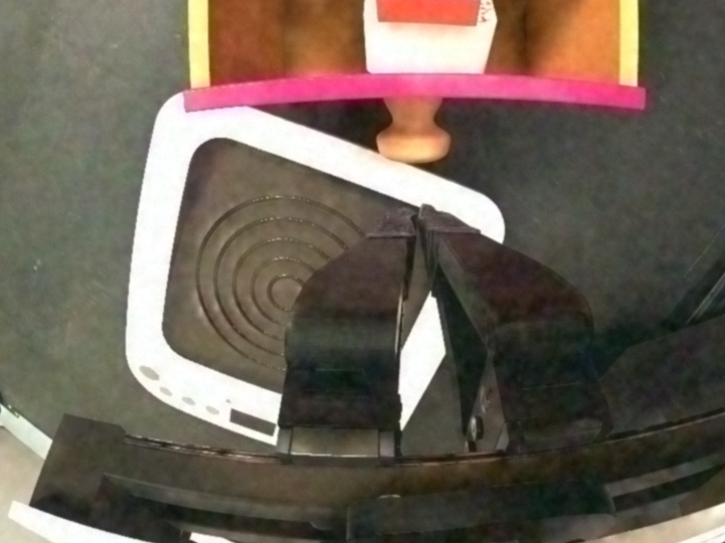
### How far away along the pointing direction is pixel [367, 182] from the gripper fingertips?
Approximately 2.1 cm.

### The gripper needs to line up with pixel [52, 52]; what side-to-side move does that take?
It comes to 19.5 cm left.

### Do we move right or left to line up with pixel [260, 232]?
Confirmed: left.

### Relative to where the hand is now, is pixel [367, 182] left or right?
Left!

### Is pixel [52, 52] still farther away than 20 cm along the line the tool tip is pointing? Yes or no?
no

